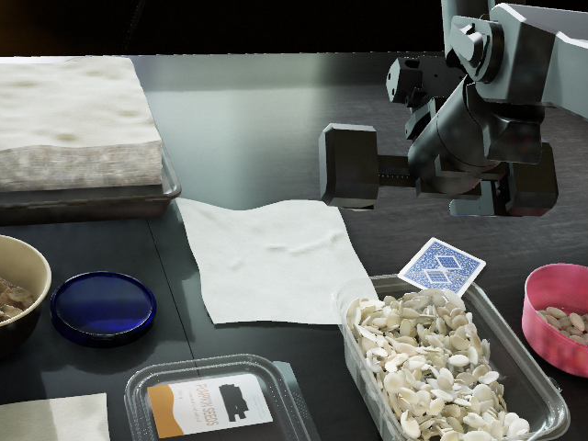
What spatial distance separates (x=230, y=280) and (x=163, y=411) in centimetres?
16.9

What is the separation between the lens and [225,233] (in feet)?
2.663

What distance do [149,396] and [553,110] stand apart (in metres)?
0.790

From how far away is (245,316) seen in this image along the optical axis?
2.363 ft

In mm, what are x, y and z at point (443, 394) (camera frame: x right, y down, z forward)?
(112, 131, 612)

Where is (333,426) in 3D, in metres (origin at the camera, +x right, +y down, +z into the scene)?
(0.031, 0.162, 0.638)

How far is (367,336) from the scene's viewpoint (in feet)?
2.132

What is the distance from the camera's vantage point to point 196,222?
812mm

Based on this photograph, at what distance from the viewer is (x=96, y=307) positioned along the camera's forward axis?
688 mm

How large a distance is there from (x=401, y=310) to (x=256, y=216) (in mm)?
217

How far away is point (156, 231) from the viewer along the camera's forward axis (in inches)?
31.57

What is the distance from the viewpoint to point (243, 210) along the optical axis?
0.845 m

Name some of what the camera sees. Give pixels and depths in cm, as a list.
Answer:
- napkin [252, 261]: 78.4 cm

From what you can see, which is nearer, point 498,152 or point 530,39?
point 530,39

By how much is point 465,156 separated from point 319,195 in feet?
1.179

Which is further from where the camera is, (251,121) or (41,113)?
(251,121)

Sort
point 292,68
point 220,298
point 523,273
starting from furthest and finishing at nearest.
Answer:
1. point 292,68
2. point 523,273
3. point 220,298

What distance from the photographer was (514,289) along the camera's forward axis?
2.683ft
